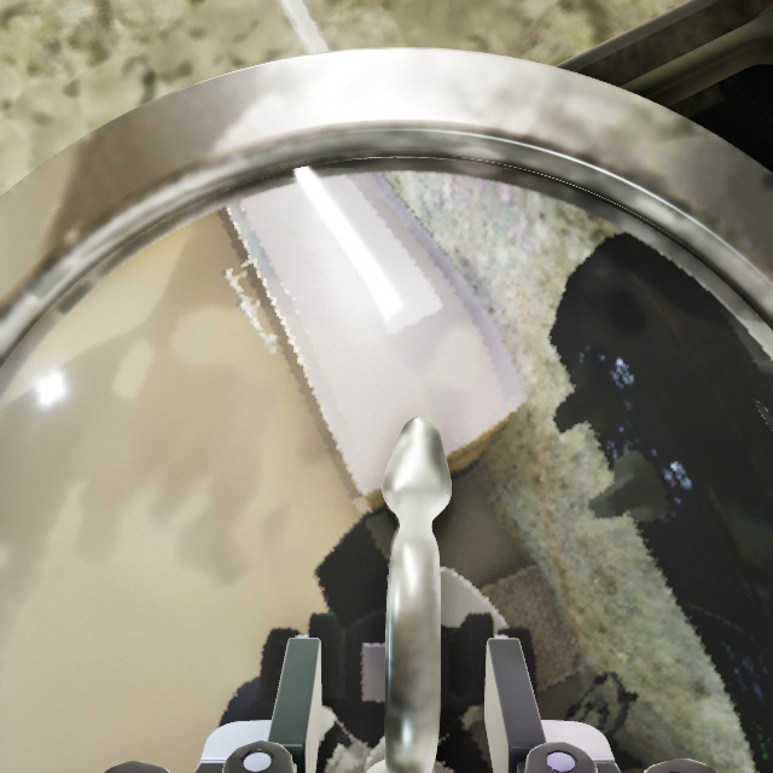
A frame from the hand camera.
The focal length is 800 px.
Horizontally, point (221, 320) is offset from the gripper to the left.
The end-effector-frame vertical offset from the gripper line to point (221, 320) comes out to 2.9 inches up.
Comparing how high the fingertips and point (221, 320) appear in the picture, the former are lower.
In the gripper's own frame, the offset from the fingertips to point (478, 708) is 0.7 inches right, 0.5 inches down and 0.3 inches forward.
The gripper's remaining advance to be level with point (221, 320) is 1.9 inches.
